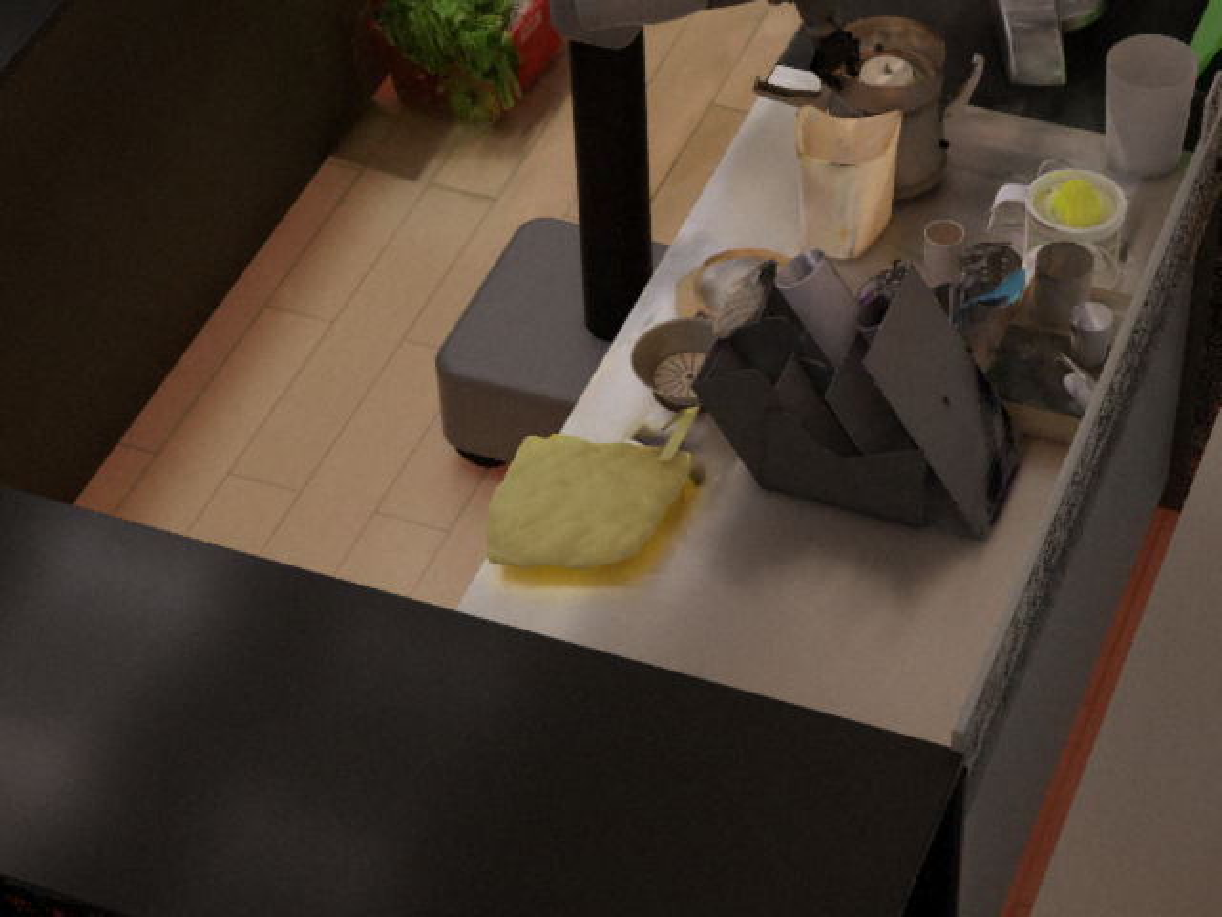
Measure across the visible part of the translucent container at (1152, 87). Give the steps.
Actual size ≈ 22.8 cm
Edge pixels: (1152, 34), (1152, 175)
Size in pixels = 175 − 34 = 141 px
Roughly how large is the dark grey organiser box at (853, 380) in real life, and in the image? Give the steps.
Actual size ≈ 46.3 cm
Edge pixels: (712, 344), (1013, 422)
Size in pixels = √((1013 − 712)² + (422 − 344)²) = 311 px
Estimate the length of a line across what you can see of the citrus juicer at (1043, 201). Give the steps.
Actual size ≈ 19.9 cm
Edge pixels: (996, 196), (1124, 211)
Size in pixels = √((1124 − 996)² + (211 − 196)²) = 129 px
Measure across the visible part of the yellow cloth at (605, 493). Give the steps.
Actual size ≈ 29.7 cm
Edge pixels: (486, 514), (685, 480)
Size in pixels = √((685 − 486)² + (514 − 480)²) = 202 px
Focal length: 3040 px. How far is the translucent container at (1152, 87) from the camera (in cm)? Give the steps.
Distance = focal length × actual size ÷ size in pixels = 3040 × 22.8 ÷ 141 = 491.6 cm
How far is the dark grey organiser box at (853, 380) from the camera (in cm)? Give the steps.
Distance = focal length × actual size ÷ size in pixels = 3040 × 46.3 ÷ 311 = 452.6 cm
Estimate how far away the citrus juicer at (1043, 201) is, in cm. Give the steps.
Distance = focal length × actual size ÷ size in pixels = 3040 × 19.9 ÷ 129 = 469.0 cm
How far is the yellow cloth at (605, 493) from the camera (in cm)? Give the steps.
Distance = focal length × actual size ÷ size in pixels = 3040 × 29.7 ÷ 202 = 447.0 cm
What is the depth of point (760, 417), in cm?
440.1
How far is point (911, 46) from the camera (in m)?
4.96
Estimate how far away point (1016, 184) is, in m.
4.74
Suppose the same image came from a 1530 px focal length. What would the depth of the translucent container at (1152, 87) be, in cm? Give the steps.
Distance = focal length × actual size ÷ size in pixels = 1530 × 22.8 ÷ 141 = 247.4 cm
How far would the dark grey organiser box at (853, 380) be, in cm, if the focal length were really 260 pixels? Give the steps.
Distance = focal length × actual size ÷ size in pixels = 260 × 46.3 ÷ 311 = 38.7 cm
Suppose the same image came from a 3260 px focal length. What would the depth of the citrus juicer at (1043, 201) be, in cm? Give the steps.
Distance = focal length × actual size ÷ size in pixels = 3260 × 19.9 ÷ 129 = 502.9 cm
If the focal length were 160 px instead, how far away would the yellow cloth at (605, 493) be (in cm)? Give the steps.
Distance = focal length × actual size ÷ size in pixels = 160 × 29.7 ÷ 202 = 23.5 cm
